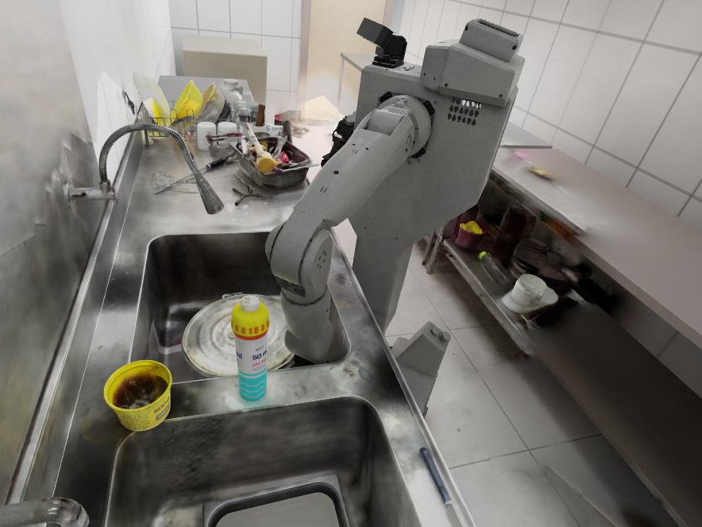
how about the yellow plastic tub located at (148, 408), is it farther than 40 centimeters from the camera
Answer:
yep
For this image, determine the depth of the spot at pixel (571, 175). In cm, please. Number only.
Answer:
234.1
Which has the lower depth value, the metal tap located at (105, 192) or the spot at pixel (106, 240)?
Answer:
metal tap located at (105, 192)
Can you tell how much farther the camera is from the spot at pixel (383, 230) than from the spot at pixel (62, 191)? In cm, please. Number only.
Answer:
41.1
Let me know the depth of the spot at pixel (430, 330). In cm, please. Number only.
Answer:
153.9
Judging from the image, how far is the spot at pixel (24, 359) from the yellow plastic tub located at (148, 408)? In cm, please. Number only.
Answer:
21.6
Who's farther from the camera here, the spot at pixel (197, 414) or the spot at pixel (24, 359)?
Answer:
spot at pixel (197, 414)
